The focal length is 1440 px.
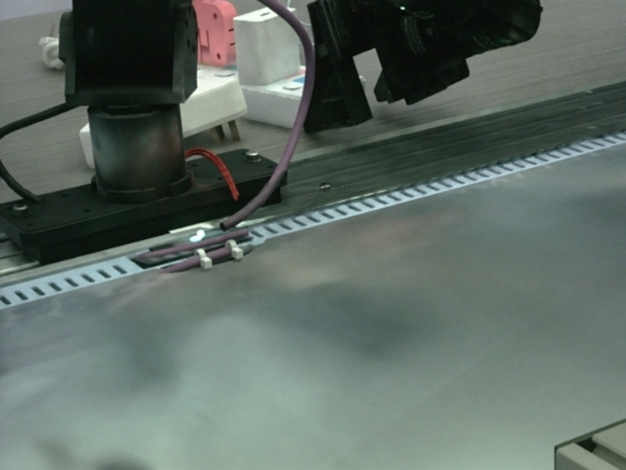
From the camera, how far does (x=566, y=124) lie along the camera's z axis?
1151 millimetres

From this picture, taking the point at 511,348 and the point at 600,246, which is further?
the point at 600,246

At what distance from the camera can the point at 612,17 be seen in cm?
150.7

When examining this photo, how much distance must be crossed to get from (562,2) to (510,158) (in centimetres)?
57.2

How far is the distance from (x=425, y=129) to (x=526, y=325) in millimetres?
415

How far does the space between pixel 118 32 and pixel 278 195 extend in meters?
0.163

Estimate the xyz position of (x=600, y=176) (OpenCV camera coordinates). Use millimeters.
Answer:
(205, -42, 1027)

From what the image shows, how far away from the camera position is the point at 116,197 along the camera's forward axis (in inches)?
37.87

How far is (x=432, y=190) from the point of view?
1.029 m

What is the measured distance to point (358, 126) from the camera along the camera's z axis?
1.187 metres

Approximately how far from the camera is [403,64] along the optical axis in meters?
1.113

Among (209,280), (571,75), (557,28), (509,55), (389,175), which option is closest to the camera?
(209,280)

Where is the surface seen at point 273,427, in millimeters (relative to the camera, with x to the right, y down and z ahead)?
(-19, 94, 705)

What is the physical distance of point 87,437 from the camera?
707mm

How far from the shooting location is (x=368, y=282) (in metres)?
0.870

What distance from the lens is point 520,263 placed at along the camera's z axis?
2.895 feet

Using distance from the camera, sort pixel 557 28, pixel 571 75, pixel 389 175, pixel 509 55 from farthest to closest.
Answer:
pixel 557 28 > pixel 509 55 > pixel 571 75 > pixel 389 175

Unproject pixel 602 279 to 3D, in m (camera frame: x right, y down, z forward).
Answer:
(0.171, 0.026, 0.851)

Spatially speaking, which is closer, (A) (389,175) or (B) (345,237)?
(B) (345,237)

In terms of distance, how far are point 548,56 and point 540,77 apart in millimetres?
76

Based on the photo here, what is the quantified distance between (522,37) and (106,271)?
1.167 ft

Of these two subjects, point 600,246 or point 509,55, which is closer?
point 600,246

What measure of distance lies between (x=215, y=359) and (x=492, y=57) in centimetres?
68.1
